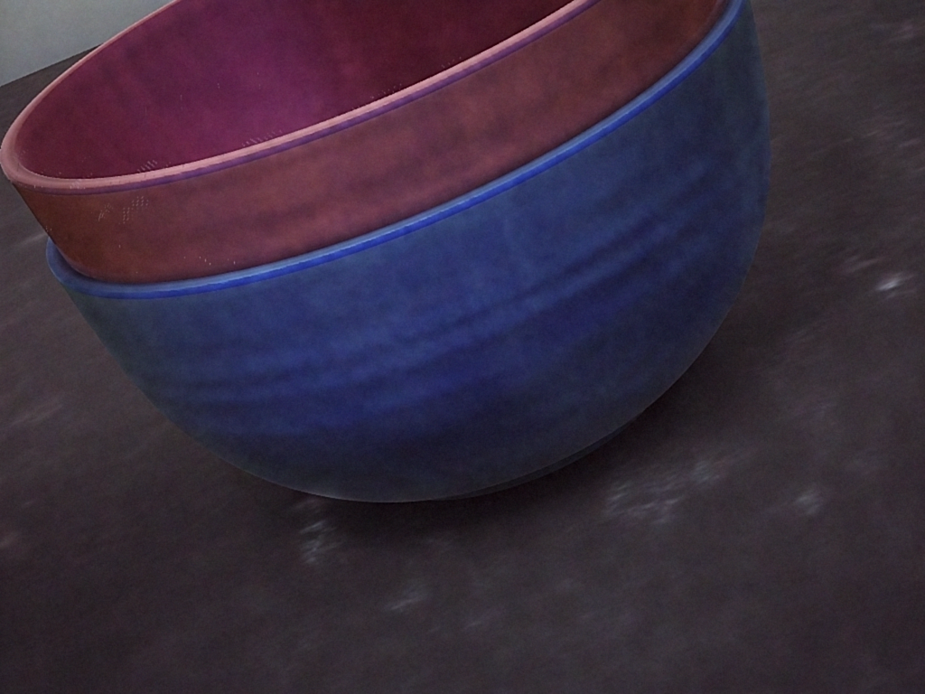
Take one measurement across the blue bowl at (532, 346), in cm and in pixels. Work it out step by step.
True span ≈ 12.3 cm
Edge pixels: (154, 406), (768, 191)
Span in the image = √((768 - 154)² + (406 - 191)²) = 651 px
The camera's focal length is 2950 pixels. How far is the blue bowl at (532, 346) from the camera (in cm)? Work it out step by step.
Depth = focal length × true span / span in the image = 2950 × 12.3 / 651 = 55.7 cm
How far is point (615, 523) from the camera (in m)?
0.55
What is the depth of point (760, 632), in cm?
49.0
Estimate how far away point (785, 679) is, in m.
0.47
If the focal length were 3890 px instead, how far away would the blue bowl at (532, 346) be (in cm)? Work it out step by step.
Depth = focal length × true span / span in the image = 3890 × 12.3 / 651 = 73.5 cm
